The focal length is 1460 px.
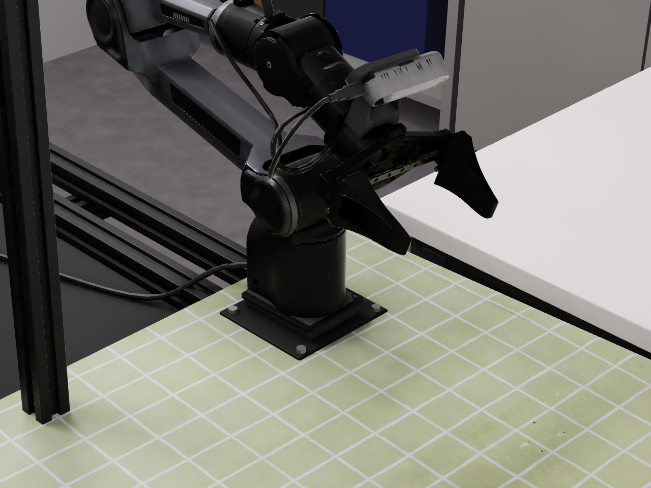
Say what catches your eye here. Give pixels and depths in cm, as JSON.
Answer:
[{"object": "wire", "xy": [100, 288], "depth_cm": 150.5}]

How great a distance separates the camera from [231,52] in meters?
1.330

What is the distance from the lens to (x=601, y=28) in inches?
117.08

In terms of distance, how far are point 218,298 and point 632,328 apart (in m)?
0.409

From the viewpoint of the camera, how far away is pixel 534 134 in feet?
5.870

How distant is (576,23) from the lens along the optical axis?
9.872 ft

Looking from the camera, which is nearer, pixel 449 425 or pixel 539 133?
pixel 449 425

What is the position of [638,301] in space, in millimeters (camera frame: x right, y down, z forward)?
(314, 57, 1465)

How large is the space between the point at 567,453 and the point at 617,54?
1853 millimetres

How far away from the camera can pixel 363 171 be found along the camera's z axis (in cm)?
122.9

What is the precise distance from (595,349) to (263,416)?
0.331 metres

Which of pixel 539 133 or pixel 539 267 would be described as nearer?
pixel 539 267

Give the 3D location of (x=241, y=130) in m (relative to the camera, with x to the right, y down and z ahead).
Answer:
(-0.079, -0.107, 1.382)

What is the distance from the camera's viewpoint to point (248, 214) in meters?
3.130

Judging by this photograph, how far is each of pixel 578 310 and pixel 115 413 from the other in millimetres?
490

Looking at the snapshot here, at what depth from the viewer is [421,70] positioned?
121.4 centimetres

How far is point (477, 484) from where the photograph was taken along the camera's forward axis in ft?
3.977

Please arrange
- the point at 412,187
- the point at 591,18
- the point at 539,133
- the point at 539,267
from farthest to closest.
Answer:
the point at 591,18 > the point at 539,133 > the point at 412,187 > the point at 539,267
